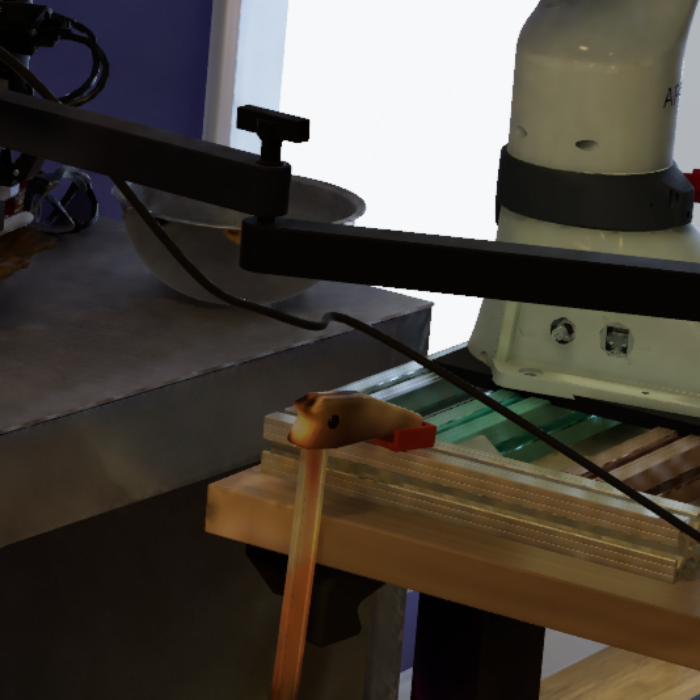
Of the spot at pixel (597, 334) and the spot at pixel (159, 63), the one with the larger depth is the spot at pixel (159, 63).
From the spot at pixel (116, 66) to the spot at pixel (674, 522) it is 1.27 metres.
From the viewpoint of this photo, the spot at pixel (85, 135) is 1.52 metres away.
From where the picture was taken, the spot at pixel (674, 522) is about 1.87 metres away.
